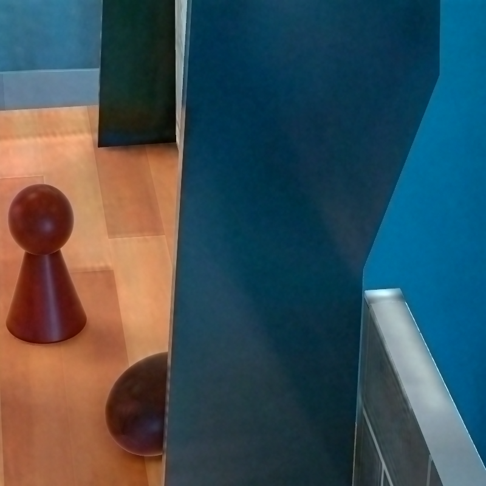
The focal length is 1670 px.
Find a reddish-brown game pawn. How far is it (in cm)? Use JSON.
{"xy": [45, 316], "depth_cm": 78.2}
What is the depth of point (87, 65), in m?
1.074
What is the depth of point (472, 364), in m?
1.250
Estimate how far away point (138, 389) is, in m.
0.688
